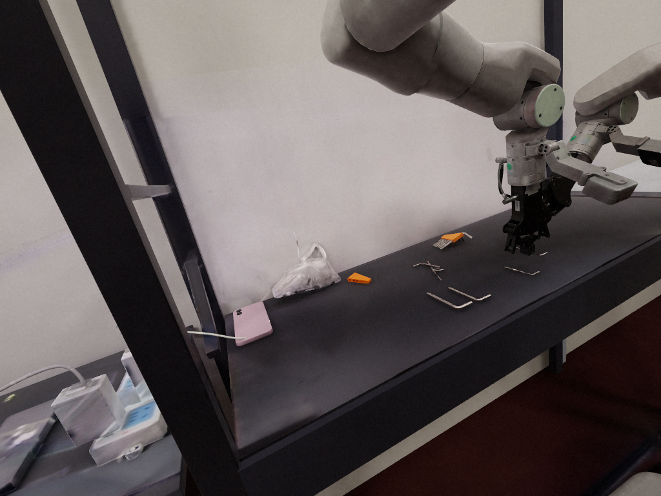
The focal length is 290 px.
Question: In this photo, does point 587,293 lie less than 300 mm from the point the shot was taken from? Answer yes or no.
Answer: no

Question: Report the depth value at the white charger at 79,403. In millimetres, please.
Answer: 339 mm

Question: Compute the depth of the white plastic bag at 325,275 in camera coordinates. In millimetres, please.
Answer: 689 mm

Question: Need depth of the pink phone at 251,327 from the camera. In millimetres, please.
Answer: 580 mm

Question: Does the gap between the lens and point 390,446 exceed 200 mm? Answer yes or no.
Answer: yes

